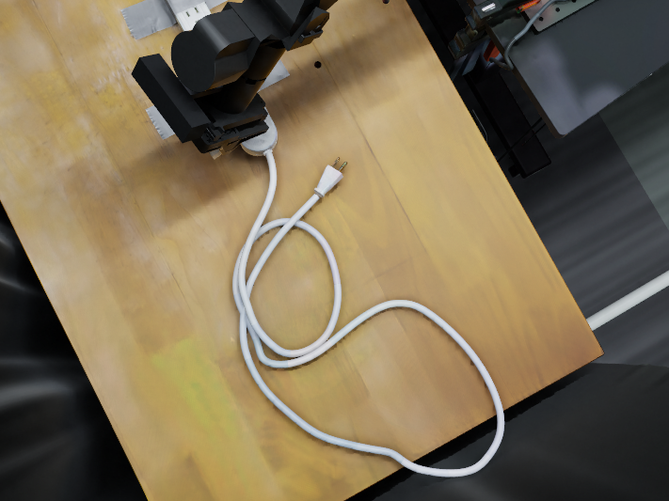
does pixel x=237, y=499 sit further than 70 inches away from the lens
Yes or no?
Answer:
No.
Where along the depth axis is pixel x=517, y=209, counting from the camera? Answer in a sentence.
Answer:
Relative to the camera, pixel x=517, y=209 sits at a depth of 40.8 inches.
What is the depth value of pixel x=160, y=456? Tell me briefly.
Answer:
The distance between the lens and pixel x=160, y=456 is 38.1 inches.
Camera distance of pixel x=347, y=420? Tell me briefly.
Answer:
The camera sees pixel x=347, y=420 at a depth of 38.8 inches.
Find the distance between pixel x=91, y=305 and the camera. Answer in a sentence.
Answer:
Relative to the camera, pixel x=91, y=305 sits at a depth of 39.0 inches.
Distance of pixel x=453, y=144 from the lens? Answer in a sentence.
Answer:
The distance from the camera to pixel x=453, y=144 comes out to 41.2 inches.
How far would I have to move to get from pixel x=517, y=209 to pixel x=44, y=11 in a straight line? Tell me briefly.
Answer:
As the crow flies, pixel x=517, y=209 to pixel x=44, y=11 is 26.7 inches.
how far away is pixel x=44, y=11 from the camera in this shot
Tell me briefly.
Answer:
Pixel x=44, y=11 is at a depth of 41.0 inches.
